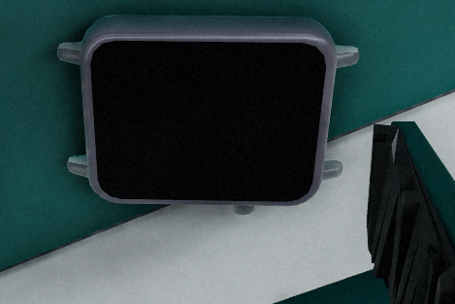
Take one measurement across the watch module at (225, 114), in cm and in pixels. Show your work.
True span ≈ 4.7 cm
Edges: (83, 113), (329, 116)
Apparent span = √((329 − 83)² + (116 − 113)²) = 246 px
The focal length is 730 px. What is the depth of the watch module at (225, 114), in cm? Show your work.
Depth = focal length × true span / apparent span = 730 × 4.7 / 246 = 13.9 cm
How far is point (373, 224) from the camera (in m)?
0.120
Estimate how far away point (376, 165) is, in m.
0.116
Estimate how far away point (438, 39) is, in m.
0.142
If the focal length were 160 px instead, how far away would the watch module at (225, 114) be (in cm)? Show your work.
Depth = focal length × true span / apparent span = 160 × 4.7 / 246 = 3.1 cm
